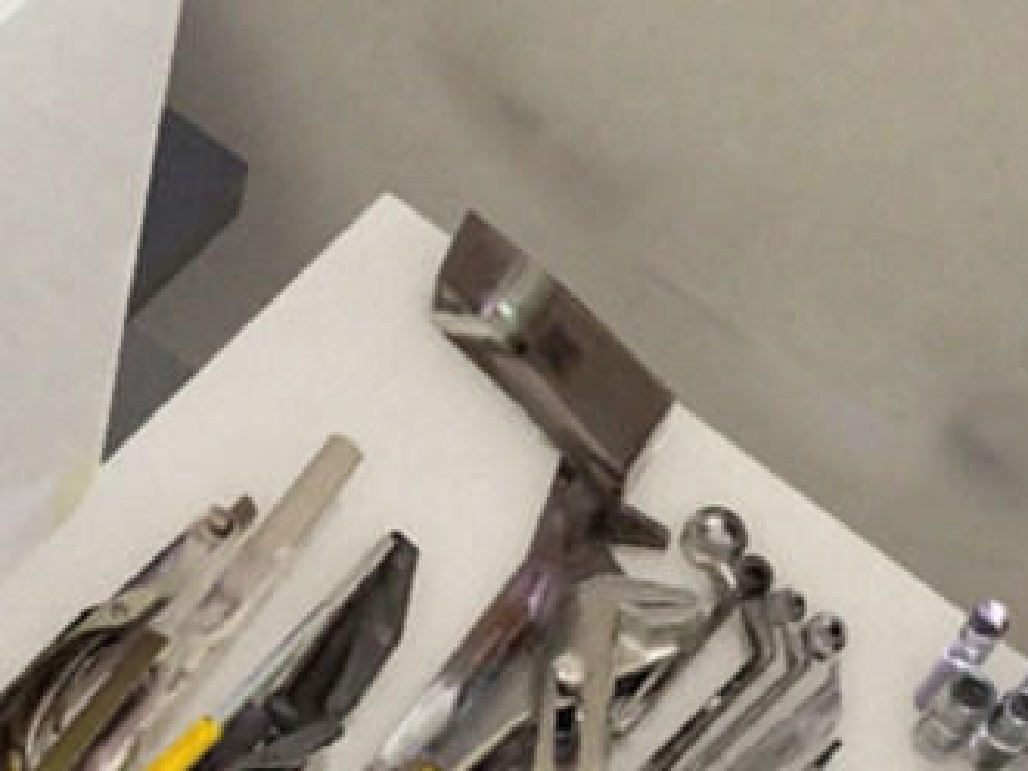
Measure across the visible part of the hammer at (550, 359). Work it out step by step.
Real size ~ 10.7 cm
Edge pixels: (446, 255), (651, 461)
Size in pixels = sqrt((651 - 446)**2 + (461 - 255)**2) = 291 px
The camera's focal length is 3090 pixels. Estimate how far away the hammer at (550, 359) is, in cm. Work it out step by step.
Depth = focal length * real size / size in pixels = 3090 * 10.7 / 291 = 113.6 cm
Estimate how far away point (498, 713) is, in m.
1.041
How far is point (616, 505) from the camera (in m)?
1.092
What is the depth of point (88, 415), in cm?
97.9
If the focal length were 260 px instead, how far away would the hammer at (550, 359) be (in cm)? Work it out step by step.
Depth = focal length * real size / size in pixels = 260 * 10.7 / 291 = 9.6 cm
